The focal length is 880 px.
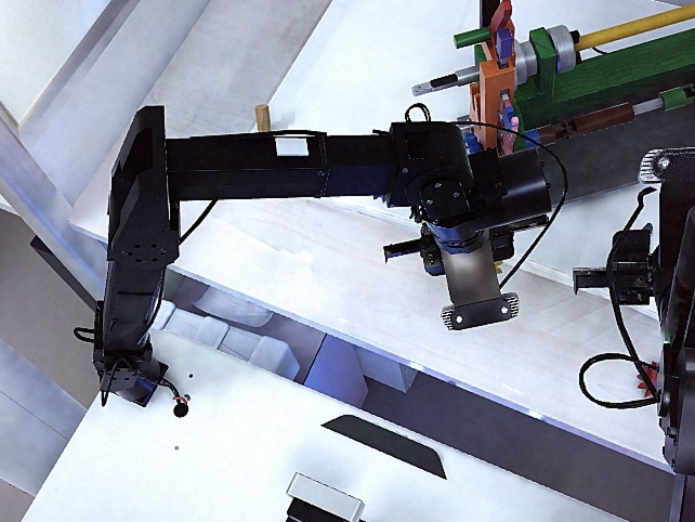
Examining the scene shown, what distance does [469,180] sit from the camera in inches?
29.09

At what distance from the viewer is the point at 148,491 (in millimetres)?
1004

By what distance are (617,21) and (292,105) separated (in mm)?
446

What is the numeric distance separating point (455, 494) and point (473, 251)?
272mm

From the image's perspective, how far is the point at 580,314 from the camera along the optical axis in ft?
3.454

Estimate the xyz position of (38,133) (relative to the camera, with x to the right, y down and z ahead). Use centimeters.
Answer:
(-39.2, -16.1, 112.7)

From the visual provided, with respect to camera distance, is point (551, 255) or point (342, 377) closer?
point (551, 255)

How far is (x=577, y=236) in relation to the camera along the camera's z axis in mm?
1037

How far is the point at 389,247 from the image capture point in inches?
35.98

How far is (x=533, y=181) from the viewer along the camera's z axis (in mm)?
769

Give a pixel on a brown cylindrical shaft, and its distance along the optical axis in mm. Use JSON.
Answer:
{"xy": [605, 115], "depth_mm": 980}

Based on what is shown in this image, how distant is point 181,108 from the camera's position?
1293 millimetres

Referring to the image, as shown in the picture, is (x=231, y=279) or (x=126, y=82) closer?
(x=231, y=279)

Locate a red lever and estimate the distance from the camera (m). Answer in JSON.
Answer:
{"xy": [506, 7], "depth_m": 0.811}

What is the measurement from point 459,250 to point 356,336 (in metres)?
0.263

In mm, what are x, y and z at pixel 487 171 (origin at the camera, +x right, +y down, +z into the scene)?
(122, -78, 772)

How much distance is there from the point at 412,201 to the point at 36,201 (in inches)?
24.16

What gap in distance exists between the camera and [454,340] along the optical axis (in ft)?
3.481

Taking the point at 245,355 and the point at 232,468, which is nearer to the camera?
the point at 232,468
